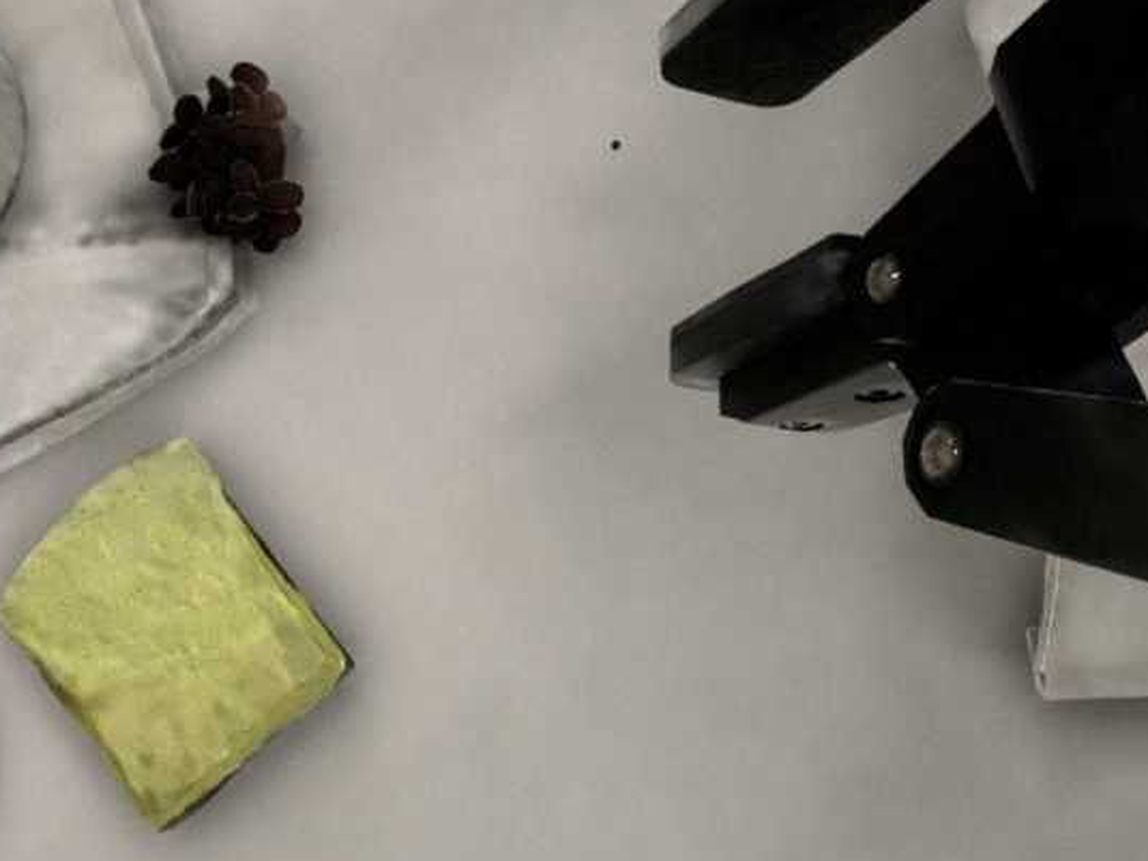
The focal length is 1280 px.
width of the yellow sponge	5 centimeters
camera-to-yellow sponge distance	25 centimeters
